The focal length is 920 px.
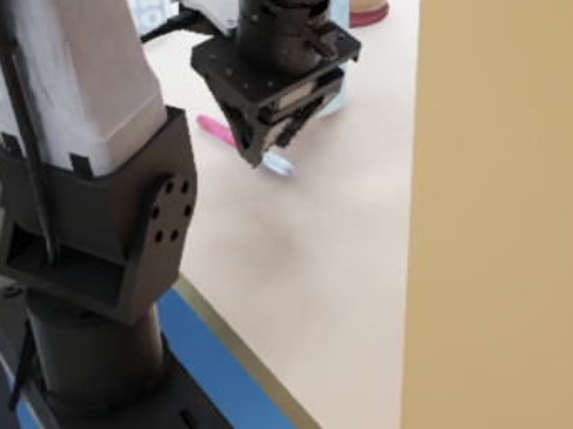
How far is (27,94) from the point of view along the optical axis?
37.7 cm

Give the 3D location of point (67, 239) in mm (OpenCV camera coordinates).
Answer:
(-102, 12, 427)

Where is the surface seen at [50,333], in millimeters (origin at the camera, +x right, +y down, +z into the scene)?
(-112, 56, 434)

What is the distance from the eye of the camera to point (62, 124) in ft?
1.239

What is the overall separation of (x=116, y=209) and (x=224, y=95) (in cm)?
21.1

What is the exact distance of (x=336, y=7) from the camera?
710 mm

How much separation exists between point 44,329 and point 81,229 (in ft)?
0.187

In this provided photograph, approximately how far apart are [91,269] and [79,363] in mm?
45

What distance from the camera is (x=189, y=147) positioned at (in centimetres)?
43.6

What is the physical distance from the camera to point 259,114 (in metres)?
0.598

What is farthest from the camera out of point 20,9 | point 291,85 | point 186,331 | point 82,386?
point 186,331

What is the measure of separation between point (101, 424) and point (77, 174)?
137 millimetres

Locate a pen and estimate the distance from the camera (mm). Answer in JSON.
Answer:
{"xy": [214, 129], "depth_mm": 726}

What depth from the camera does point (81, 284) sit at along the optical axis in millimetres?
432

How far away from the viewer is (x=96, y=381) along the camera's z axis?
44.8 centimetres

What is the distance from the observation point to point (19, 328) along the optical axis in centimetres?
51.6

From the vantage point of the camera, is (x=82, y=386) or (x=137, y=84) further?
(x=82, y=386)

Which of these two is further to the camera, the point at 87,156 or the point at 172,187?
the point at 172,187
